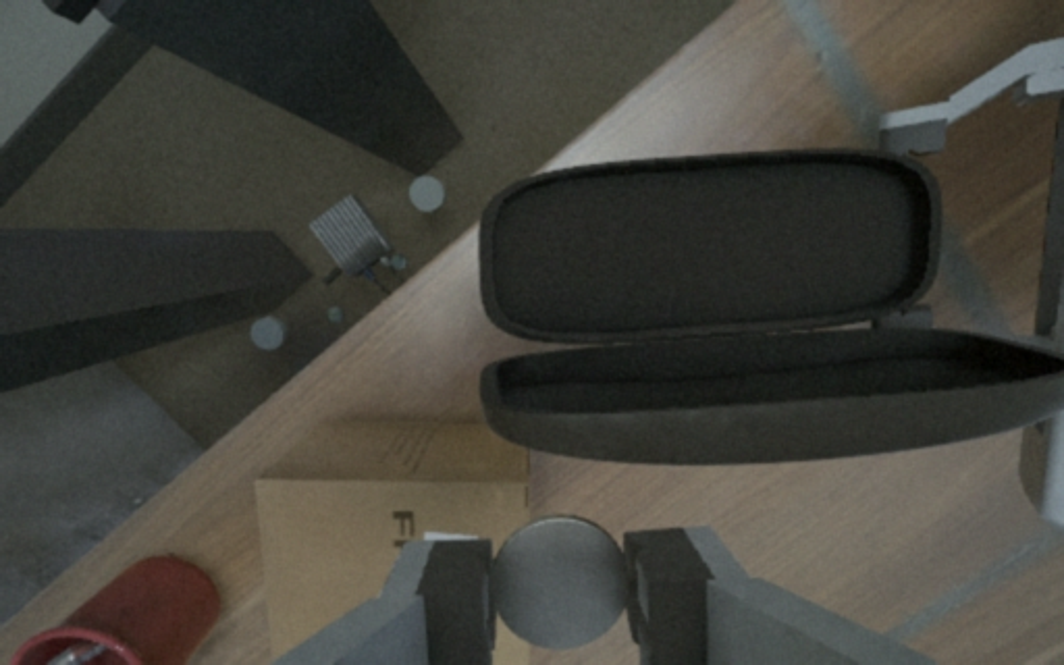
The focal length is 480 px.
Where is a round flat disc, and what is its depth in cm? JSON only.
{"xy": [551, 584], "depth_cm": 8.2}
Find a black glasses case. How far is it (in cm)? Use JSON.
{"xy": [695, 260], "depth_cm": 18.0}
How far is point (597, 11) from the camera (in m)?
1.067
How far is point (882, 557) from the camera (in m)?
0.372
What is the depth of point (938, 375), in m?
0.149
